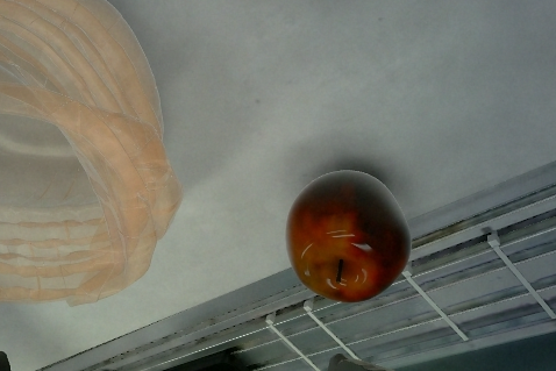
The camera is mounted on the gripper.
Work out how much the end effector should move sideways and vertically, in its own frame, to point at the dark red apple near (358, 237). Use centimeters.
The in-plane displacement from the gripper axis to the dark red apple near (358, 237) amounts to 9.6 centimetres right and 8.1 centimetres down.
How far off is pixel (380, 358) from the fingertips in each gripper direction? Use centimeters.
Head 16.8 centimetres right, 29.2 centimetres down and 25.1 centimetres forward.
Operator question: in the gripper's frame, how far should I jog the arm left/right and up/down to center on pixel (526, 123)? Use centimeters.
The in-plane displacement from the gripper axis to pixel (526, 123) amounts to 19.7 centimetres right and 2.8 centimetres down.
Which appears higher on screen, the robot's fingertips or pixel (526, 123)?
Pixel (526, 123) is higher in the picture.
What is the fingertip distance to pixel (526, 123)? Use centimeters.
About 27.6 centimetres from pixel (526, 123).
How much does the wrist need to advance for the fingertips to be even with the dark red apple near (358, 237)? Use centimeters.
Something like 15.2 centimetres.
